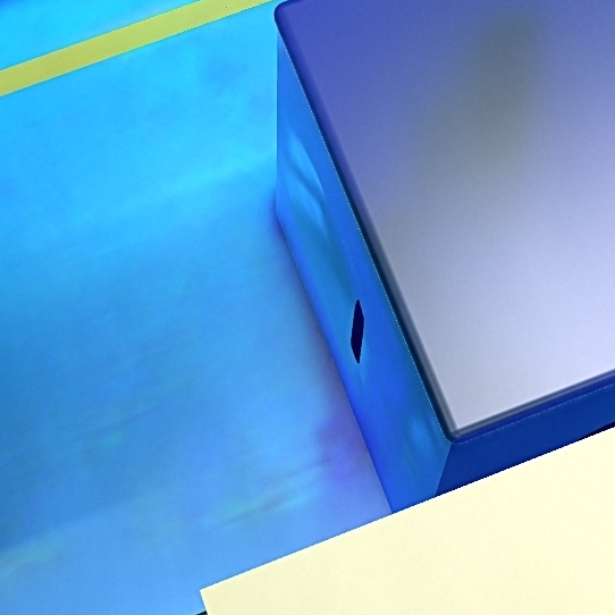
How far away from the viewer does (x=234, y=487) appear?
1196 millimetres

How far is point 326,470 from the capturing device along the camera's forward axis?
47.04 inches

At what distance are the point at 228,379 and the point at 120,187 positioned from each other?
10.89 inches

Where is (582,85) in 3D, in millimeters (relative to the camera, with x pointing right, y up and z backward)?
(199, 161, -751)

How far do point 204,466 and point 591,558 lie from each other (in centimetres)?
85.3

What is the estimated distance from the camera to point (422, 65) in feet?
2.502

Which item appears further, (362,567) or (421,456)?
(421,456)

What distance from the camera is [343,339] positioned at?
107.5 cm

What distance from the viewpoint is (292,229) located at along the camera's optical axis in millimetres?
1176

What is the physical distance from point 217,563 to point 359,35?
2.123 ft

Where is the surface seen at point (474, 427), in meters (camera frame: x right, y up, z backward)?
(0.111, -0.080, -0.697)

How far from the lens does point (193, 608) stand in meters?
1.167

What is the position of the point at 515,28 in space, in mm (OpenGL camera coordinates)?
(154, 206, -765)

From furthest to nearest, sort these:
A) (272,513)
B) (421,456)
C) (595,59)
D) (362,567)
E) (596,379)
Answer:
(272,513), (421,456), (595,59), (596,379), (362,567)

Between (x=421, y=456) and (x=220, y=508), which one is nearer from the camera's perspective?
(x=421, y=456)

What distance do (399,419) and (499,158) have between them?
0.259 meters

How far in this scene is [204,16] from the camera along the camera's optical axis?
52.92 inches

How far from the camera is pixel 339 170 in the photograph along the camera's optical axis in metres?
0.751

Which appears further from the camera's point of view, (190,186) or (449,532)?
(190,186)

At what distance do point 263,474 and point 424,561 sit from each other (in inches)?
32.30

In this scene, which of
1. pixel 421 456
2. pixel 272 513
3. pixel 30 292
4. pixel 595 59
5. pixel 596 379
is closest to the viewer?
pixel 596 379

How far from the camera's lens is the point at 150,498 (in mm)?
1199

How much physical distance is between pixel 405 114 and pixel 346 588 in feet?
1.454
